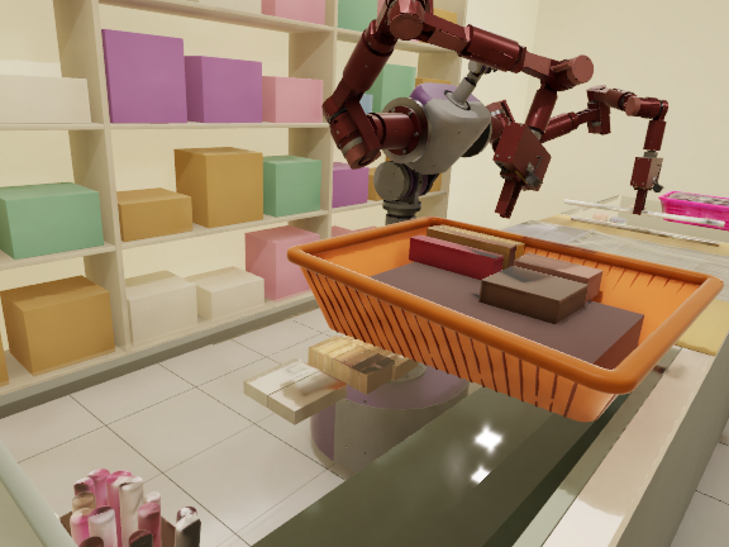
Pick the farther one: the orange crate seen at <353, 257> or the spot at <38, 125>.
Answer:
spot at <38, 125>
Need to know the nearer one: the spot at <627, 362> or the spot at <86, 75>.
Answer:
spot at <627, 362>
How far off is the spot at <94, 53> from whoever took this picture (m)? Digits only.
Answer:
1.98
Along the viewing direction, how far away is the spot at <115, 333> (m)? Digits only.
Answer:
2.39
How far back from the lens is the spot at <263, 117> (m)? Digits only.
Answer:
2.73
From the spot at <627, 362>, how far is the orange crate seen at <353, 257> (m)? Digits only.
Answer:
0.52
